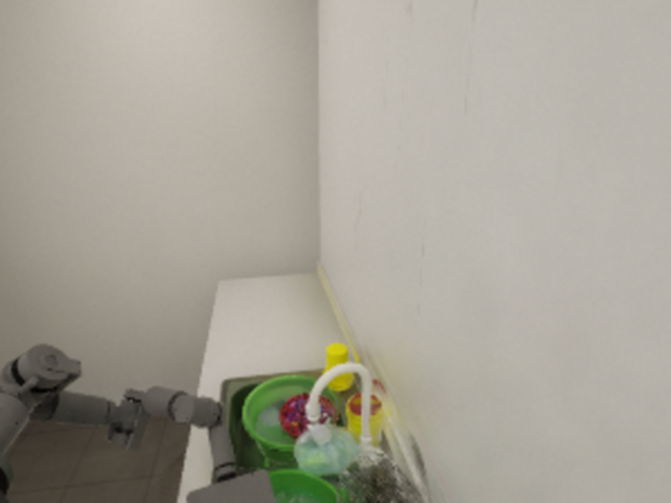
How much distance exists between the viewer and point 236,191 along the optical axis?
1.99m

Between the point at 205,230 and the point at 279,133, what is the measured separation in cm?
64.1

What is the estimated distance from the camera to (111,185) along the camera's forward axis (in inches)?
72.25

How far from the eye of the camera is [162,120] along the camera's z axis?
1.81 metres

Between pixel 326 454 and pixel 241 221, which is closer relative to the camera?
pixel 326 454

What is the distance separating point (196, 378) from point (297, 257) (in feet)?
3.60

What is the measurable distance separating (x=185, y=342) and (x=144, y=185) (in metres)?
0.97

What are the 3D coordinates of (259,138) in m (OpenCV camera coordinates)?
(-0.422, -0.550, 1.939)

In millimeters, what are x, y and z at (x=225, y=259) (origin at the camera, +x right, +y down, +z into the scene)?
(-675, 57, 2087)

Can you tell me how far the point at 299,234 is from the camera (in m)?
2.14

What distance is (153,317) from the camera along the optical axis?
2.09 m

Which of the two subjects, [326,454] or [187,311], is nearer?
[326,454]

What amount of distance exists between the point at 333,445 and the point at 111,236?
169.3 centimetres

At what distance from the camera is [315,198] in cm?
210.0

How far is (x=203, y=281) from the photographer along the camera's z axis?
6.878ft

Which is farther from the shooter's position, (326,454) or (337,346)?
(337,346)

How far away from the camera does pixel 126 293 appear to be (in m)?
2.01
